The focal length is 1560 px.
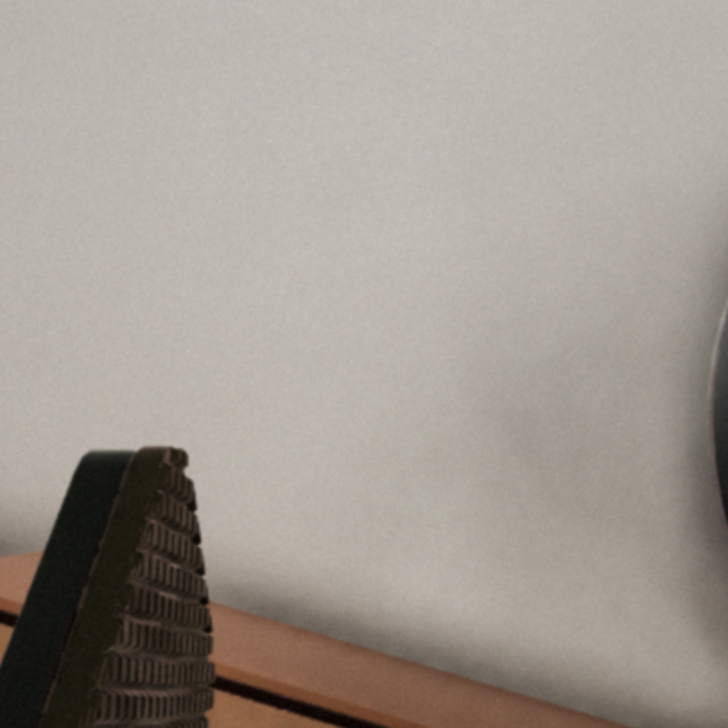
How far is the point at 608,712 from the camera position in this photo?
0.799 feet

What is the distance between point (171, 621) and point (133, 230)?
0.183 metres

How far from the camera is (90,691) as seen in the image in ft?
0.229

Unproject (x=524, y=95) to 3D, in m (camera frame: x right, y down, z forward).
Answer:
(0.026, -0.044, 0.252)

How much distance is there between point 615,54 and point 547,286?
39mm

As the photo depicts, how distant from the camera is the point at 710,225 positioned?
0.246 m

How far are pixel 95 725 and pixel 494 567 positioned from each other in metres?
0.181

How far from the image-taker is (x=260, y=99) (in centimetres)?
26.0

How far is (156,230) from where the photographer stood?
26.1 centimetres

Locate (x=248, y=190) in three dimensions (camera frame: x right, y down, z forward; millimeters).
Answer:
(-19, -29, 259)

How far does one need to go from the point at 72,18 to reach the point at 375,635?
11.5cm

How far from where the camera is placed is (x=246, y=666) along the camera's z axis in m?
0.209

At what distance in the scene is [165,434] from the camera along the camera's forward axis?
10.19 inches

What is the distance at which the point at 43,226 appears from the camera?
0.868 ft

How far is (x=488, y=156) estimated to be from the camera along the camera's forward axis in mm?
252

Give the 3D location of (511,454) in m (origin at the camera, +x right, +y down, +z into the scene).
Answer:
(0.024, 0.014, 0.249)
